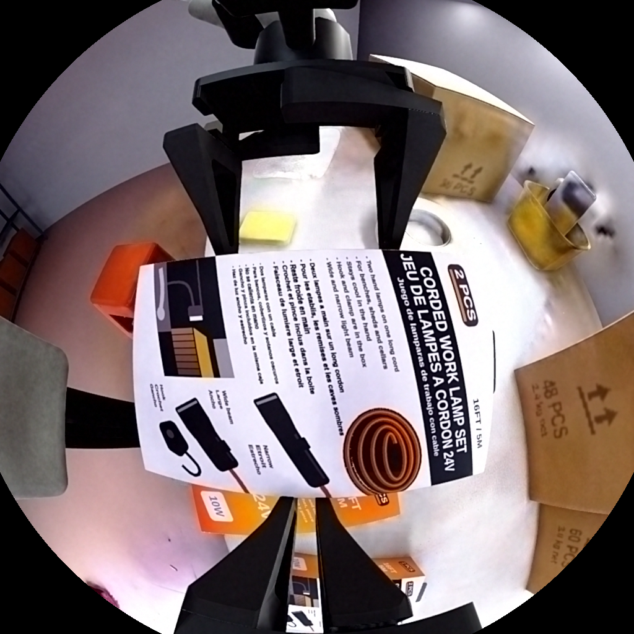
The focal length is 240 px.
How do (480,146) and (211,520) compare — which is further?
(480,146)

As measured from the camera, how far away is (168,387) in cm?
8.8

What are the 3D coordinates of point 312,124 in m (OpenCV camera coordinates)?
(-0.003, -0.112, 0.110)

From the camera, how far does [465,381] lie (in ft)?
0.280

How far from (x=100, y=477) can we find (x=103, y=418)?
112.9 centimetres

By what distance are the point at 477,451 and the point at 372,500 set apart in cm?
10.7

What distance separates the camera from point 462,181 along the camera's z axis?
38.6cm

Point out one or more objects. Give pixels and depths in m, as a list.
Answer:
- yellow container (550,252): 0.302 m
- grey pack (560,204): 0.256 m

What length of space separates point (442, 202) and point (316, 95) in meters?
0.460

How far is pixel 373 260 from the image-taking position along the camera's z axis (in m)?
0.093

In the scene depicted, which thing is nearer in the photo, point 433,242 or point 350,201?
point 433,242

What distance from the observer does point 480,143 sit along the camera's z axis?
296 mm

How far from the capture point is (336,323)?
0.090m

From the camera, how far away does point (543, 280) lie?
0.346m

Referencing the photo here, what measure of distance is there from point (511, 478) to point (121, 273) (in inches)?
45.65

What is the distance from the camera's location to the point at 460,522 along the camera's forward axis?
199 mm

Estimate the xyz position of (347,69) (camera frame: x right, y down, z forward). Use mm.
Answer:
(13, -104, 63)

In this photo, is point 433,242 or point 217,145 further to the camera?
point 433,242
